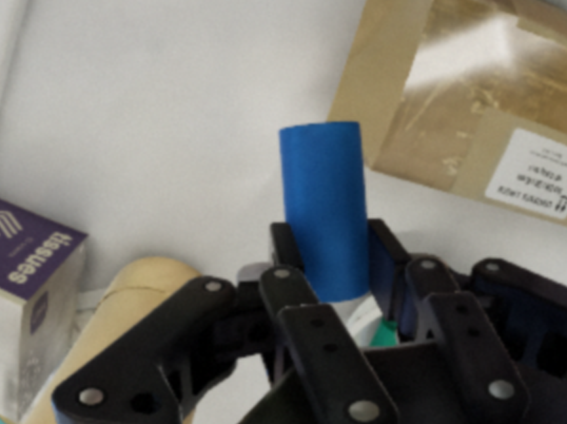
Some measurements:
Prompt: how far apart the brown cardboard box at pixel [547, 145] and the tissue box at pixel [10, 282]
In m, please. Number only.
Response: 0.359

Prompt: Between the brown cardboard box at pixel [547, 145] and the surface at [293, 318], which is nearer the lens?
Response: surface at [293, 318]

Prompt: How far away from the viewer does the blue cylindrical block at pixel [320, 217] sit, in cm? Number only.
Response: 15.5

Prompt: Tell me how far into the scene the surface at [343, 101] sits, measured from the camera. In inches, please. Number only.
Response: 10.7

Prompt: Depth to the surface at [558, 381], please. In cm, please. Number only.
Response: 8.2

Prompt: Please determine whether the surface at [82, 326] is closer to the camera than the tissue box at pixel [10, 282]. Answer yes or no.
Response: No

